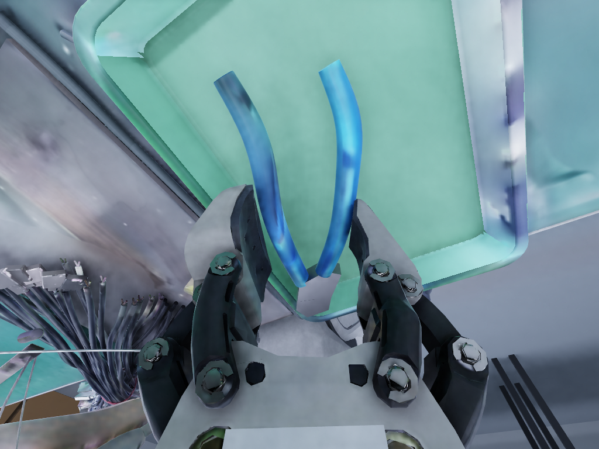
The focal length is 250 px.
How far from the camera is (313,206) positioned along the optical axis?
0.561ft

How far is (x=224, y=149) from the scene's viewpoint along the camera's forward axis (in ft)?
0.491

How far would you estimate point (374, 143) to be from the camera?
14.5 centimetres

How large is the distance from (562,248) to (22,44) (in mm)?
1689

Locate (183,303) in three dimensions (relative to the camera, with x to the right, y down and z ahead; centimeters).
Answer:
(-10.6, 7.3, 23.4)

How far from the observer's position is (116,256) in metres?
0.201

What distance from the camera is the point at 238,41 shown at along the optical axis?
0.119 meters

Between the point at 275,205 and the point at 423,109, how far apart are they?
9.3 cm

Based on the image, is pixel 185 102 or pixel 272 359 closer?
pixel 272 359

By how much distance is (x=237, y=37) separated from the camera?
0.118 meters

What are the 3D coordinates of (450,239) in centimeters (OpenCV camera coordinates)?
(11.0, 1.1, 18.5)

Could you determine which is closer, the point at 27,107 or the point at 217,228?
the point at 217,228

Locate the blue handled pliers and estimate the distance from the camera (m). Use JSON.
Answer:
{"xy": [254, 137], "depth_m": 0.101}

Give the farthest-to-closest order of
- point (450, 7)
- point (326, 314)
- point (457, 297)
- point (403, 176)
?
point (457, 297) → point (326, 314) → point (403, 176) → point (450, 7)

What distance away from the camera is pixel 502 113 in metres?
0.119

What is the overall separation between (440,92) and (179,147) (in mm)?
137

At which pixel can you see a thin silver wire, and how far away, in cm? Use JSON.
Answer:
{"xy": [121, 349], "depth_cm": 11.5}

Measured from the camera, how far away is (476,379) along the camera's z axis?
0.223 ft
